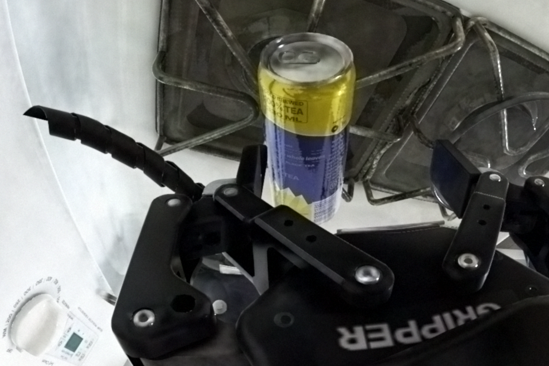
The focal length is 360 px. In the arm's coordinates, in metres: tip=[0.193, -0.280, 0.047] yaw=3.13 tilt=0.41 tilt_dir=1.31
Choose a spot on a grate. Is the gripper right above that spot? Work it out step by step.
Grate: pixel (497, 77)
Going straight down, the gripper lands at: (342, 107)
Gap right in the image ≈ 0.118 m
Gap up in the image ≈ -0.005 m (measured parallel to the ground, though from here the point appears above the landing spot)
Image right, in the arm's axes = (cos(yaw), sin(yaw)) = (cos(3.13), sin(3.13)) = (-1.000, 0.012)
Image up, in the arm's axes = (-sin(yaw), cos(yaw)) = (-0.012, -1.000)
Move = gap right × image right + gap up × image up = 0.118 × (-1.000, 0.012) + (-0.005) × (-0.012, -1.000) = (-0.118, 0.006) m
Target = tip + move = (0.193, -0.280) + (-0.118, 0.006) = (0.075, -0.274) m
Distance to move = √((-0.118)² + 0.006²) = 0.118 m
Lined up (within 0.02 m)? 0.118 ≥ 0.02, so no
